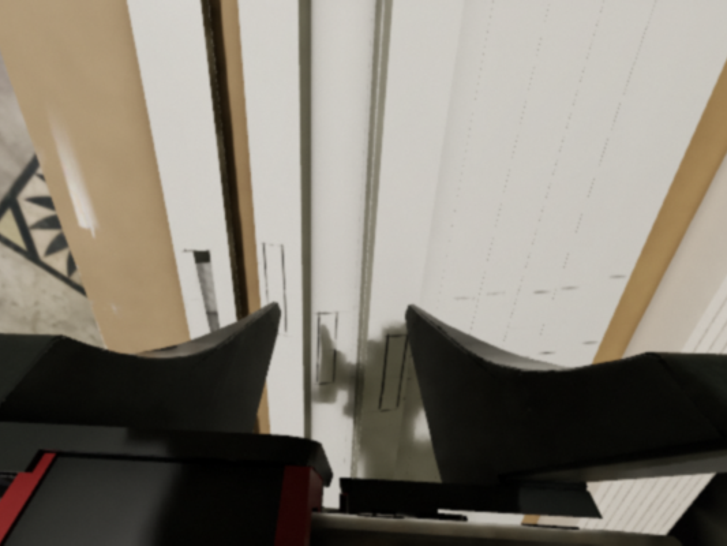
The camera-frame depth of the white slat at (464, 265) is 258mm.
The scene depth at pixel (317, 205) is 205mm.
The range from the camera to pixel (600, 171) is 256mm.
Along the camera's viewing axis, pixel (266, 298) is 220mm out.
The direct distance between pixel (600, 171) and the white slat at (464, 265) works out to 140mm.
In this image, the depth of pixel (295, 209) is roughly 187mm.
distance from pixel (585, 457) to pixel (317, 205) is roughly 195mm
